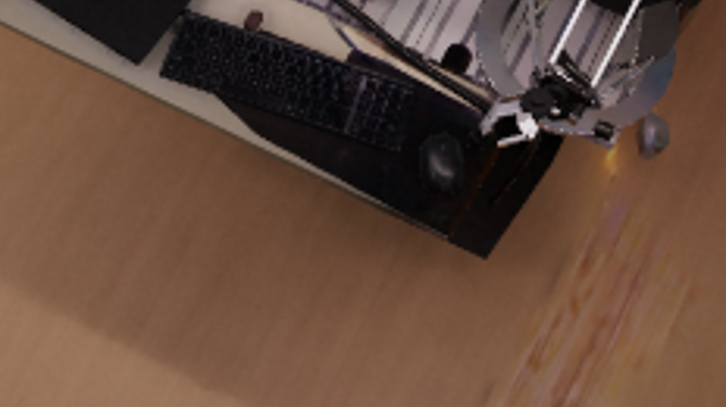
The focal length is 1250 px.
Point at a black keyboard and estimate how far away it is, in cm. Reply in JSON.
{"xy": [342, 101], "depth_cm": 177.5}
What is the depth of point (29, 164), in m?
2.569
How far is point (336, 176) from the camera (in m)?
1.758
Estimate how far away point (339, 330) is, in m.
2.478
